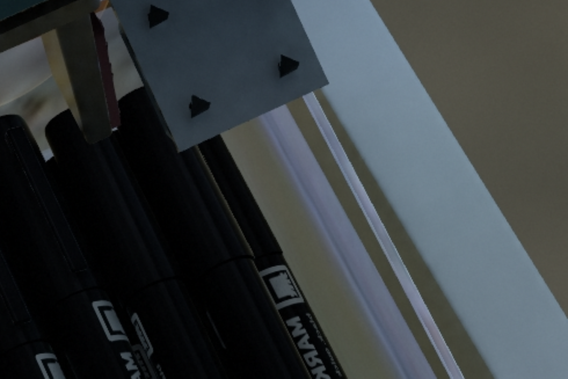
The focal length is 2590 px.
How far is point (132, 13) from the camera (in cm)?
41.9
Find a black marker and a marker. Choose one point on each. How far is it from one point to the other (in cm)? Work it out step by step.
Black marker: at (191, 348), depth ≈ 54.9 cm
Marker: at (84, 314), depth ≈ 55.3 cm
Gap across the image ≈ 2.4 cm
Depth gap = 55.3 − 54.9 = 0.4 cm
Straight-line distance = √(gap across the image² + depth gap²) = √(2.4² + 0.4²) = 2.4 cm
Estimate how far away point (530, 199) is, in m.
1.431
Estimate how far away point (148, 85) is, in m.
0.418
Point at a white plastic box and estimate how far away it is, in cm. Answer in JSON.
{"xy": [269, 160], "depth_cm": 55.0}
